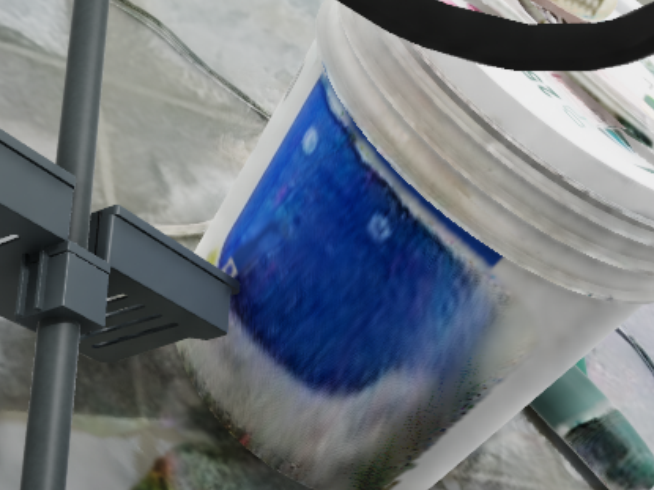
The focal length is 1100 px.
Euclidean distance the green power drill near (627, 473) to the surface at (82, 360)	48.5 centimetres
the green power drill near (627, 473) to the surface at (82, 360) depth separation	18.8 centimetres
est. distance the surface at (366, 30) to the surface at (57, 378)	27.0 centimetres
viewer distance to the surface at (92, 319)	59.4 centimetres
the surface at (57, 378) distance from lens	57.1 centimetres
